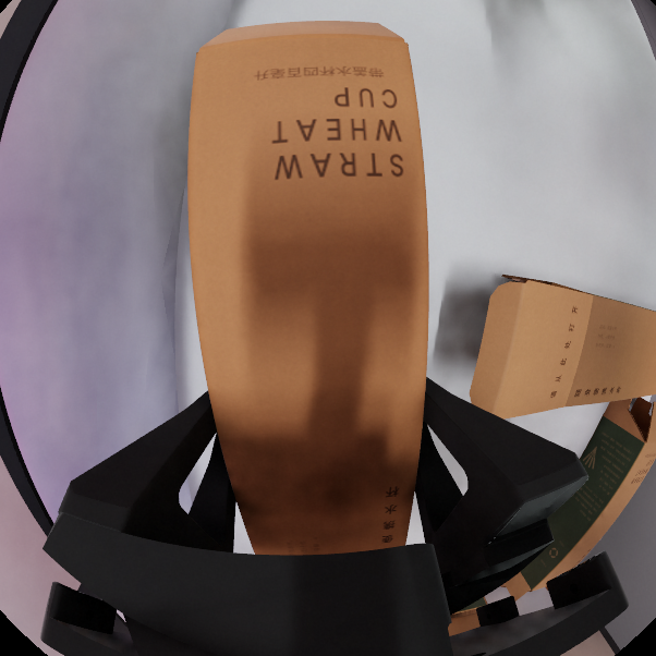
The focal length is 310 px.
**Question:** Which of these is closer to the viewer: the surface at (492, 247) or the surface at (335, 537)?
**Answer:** The surface at (335, 537).

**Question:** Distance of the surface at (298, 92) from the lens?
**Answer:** 63 millimetres.

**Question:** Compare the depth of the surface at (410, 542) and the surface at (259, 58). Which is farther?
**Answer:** The surface at (410, 542).

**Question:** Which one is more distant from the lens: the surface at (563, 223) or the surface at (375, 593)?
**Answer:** The surface at (563, 223).

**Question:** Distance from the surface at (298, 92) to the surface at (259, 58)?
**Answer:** 17 millimetres.

